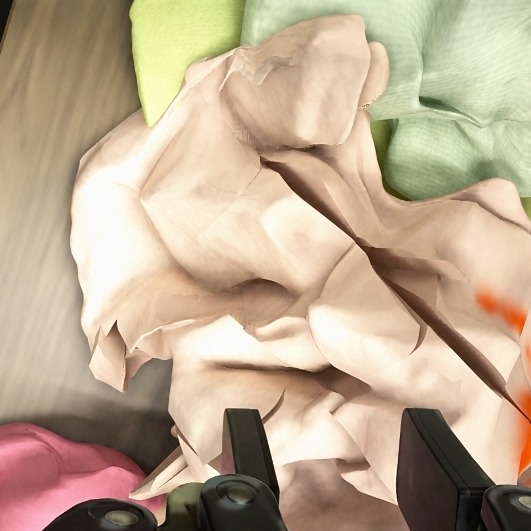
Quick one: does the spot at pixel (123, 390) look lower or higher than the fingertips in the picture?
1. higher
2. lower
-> 1. higher
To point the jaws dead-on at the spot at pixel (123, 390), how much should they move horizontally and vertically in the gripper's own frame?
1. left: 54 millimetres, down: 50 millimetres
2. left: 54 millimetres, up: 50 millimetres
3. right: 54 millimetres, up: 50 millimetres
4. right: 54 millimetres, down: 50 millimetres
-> 1. left: 54 millimetres, down: 50 millimetres
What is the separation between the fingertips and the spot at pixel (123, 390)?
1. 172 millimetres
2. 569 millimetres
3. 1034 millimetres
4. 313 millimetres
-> 1. 172 millimetres
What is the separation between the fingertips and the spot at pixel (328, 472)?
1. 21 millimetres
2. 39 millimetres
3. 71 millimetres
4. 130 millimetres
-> 4. 130 millimetres
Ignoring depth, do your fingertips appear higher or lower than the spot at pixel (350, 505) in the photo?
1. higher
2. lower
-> 1. higher
